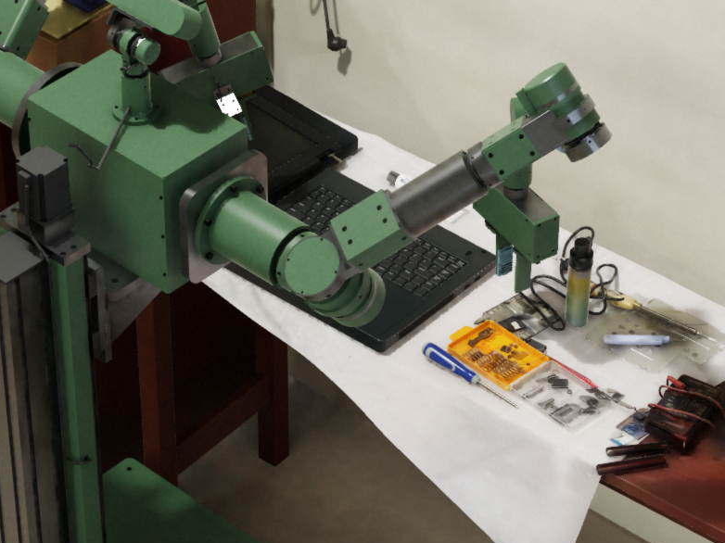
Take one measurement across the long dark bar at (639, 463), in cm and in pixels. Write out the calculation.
Real span ≈ 9.9 cm
Edge pixels: (596, 470), (665, 459)
Apparent span = √((665 - 596)² + (470 - 459)²) = 70 px
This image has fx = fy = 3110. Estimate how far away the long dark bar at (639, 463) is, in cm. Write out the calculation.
Distance from the camera = focal length × real span / apparent span = 3110 × 9.9 / 70 = 439.8 cm
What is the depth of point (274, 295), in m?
4.593
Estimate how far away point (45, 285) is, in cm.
422.2
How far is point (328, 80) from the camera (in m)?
5.116
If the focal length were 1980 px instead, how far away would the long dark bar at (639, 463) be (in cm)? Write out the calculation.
Distance from the camera = focal length × real span / apparent span = 1980 × 9.9 / 70 = 280.0 cm
